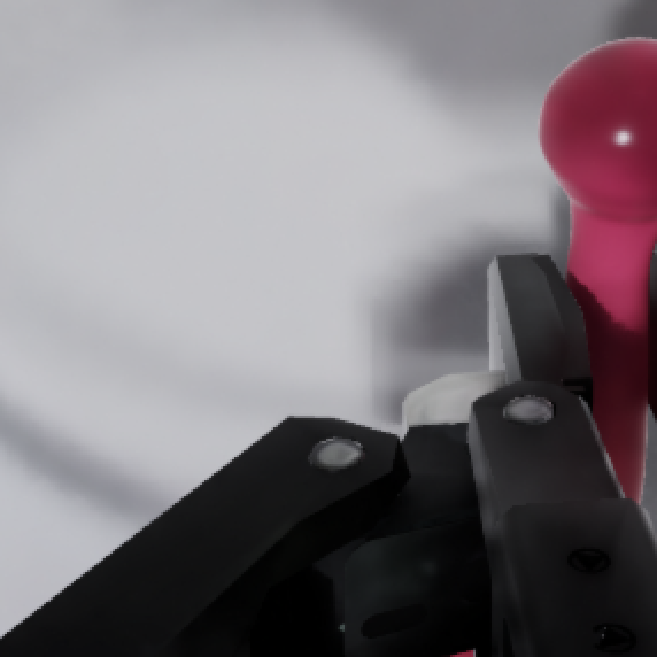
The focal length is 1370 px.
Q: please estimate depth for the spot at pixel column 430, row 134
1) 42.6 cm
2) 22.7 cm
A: 2
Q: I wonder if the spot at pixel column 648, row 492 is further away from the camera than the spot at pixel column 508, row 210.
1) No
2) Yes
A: 2
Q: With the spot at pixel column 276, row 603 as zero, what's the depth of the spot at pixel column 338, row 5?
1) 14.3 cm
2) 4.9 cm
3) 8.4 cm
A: 3
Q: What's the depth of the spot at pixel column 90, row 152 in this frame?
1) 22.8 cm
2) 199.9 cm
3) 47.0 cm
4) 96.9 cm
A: 1
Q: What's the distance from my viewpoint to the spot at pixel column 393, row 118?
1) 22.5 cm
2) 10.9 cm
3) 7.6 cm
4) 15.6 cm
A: 1
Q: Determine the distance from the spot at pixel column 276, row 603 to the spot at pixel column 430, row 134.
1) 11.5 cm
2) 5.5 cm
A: 1
